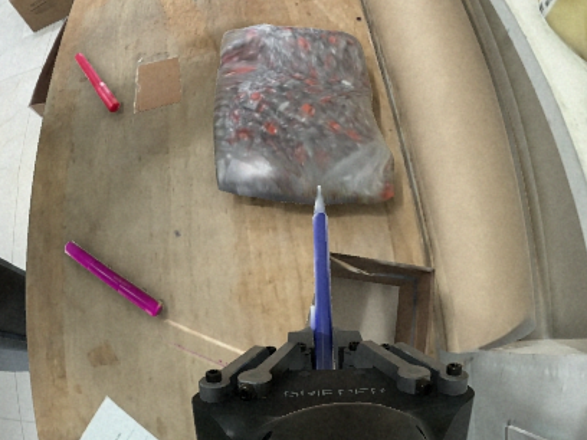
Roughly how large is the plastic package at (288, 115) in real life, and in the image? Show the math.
Actual size ≈ 16.8 cm
Edge pixels: (213, 115), (374, 115)
Size in the image = 374 - 213 = 161 px
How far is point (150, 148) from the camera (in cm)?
41.4
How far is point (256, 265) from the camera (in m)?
0.384
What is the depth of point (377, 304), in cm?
37.1
